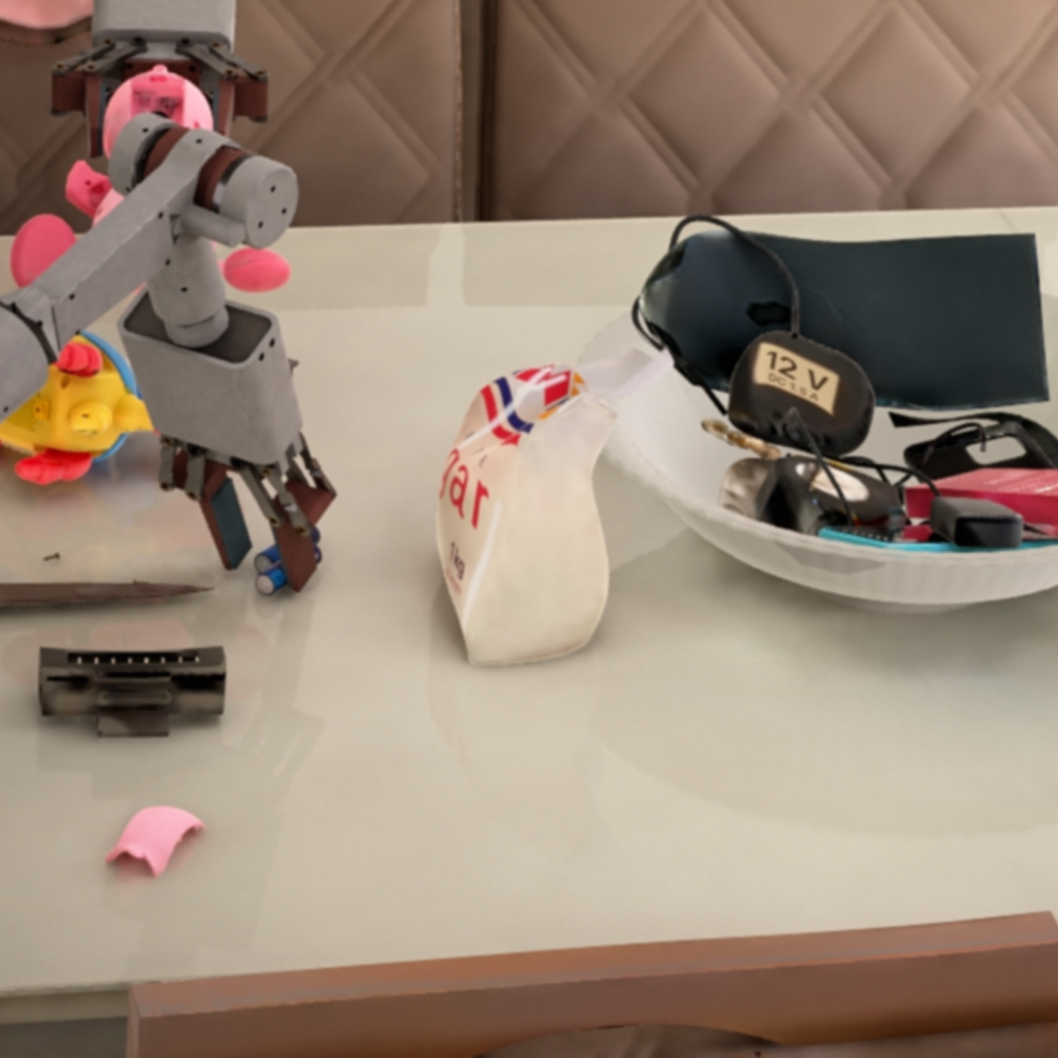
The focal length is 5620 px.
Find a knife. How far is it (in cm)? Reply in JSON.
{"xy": [49, 593], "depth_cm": 313.1}
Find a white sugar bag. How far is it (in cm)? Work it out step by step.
Pixel: (524, 571)
Edge pixels: (488, 664), (572, 367)
Size in the image = sqrt((572 - 488)^2 + (664 - 367)^2) = 309 px
True size ≈ 17.4 cm
Distance from the camera = focal length * true size / size in the image = 5620 * 17.4 / 309 = 316.5 cm
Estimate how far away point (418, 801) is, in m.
2.969
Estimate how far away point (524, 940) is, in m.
2.849
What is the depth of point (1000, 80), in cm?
392.4
